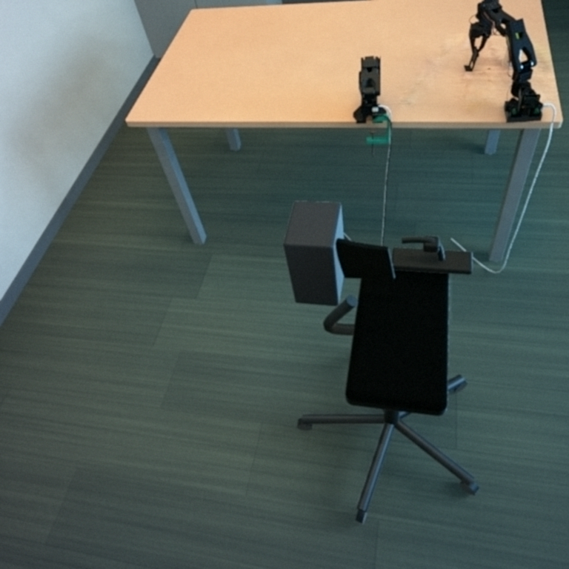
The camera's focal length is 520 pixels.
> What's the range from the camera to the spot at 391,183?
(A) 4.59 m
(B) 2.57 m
B
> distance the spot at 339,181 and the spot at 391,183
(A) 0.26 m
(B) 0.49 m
A
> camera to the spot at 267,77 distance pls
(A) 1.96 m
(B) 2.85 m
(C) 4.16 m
A
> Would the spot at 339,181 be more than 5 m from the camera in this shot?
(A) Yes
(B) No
B
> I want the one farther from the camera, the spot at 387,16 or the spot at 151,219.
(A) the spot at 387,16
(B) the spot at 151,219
B
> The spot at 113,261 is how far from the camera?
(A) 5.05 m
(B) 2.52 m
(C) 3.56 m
B
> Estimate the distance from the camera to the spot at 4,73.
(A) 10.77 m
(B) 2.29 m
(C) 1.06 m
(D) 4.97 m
B
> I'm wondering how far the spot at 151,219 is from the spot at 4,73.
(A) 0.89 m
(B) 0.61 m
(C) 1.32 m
A
